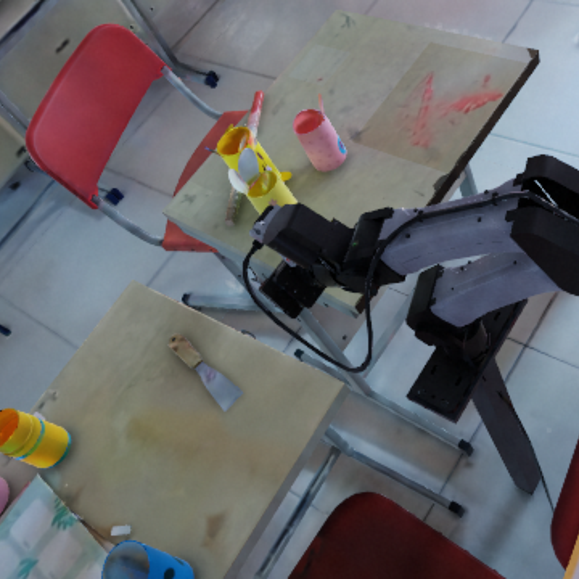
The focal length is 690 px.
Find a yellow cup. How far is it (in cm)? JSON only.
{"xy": [7, 428], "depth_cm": 106.4}
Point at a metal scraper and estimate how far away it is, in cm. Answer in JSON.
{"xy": [222, 391], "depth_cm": 106.6}
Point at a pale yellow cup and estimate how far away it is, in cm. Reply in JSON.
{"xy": [256, 188], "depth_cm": 112.5}
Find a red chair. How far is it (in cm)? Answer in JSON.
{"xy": [103, 95], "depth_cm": 171.2}
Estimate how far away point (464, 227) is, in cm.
68.1
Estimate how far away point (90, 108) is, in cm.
168.2
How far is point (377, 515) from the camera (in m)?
1.21
